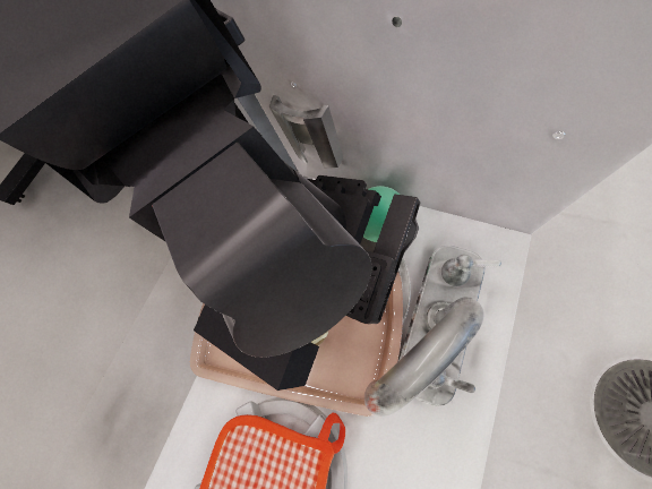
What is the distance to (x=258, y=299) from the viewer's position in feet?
0.300

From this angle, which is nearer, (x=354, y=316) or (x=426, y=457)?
(x=354, y=316)

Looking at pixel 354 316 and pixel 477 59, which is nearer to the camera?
pixel 477 59

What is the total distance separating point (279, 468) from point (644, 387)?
2.627ft

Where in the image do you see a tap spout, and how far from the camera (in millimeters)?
(453, 323), 147 millimeters

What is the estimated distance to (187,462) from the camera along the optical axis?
31.2 cm

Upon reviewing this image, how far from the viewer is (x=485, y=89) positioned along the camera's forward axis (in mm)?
165

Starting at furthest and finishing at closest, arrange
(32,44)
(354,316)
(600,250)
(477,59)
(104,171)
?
(600,250)
(354,316)
(477,59)
(104,171)
(32,44)

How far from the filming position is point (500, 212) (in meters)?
0.280

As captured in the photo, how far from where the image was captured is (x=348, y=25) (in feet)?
0.545

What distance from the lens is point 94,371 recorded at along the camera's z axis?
0.885m

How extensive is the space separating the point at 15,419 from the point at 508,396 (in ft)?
4.214

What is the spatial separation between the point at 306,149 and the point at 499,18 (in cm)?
21.7

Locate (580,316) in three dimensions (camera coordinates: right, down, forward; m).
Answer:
(0.612, 0.172, 0.623)

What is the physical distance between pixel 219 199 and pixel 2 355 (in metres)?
1.301

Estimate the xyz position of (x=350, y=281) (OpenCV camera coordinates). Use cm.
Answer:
(1.1, 1.5, 11.5)

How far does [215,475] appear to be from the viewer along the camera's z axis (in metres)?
0.271

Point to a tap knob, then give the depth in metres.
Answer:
[463, 267], 0.242 metres

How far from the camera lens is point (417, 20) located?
14.7cm
